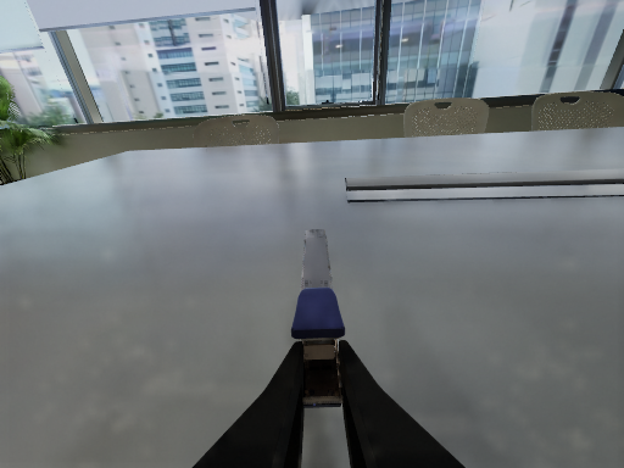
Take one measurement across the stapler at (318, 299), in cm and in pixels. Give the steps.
Actual span ≈ 8.8 cm
Endpoints: (318, 229), (318, 408)
Apparent span = 408 − 229 = 179 px
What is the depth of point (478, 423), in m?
0.140
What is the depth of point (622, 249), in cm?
27.2
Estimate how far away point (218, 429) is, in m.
0.144
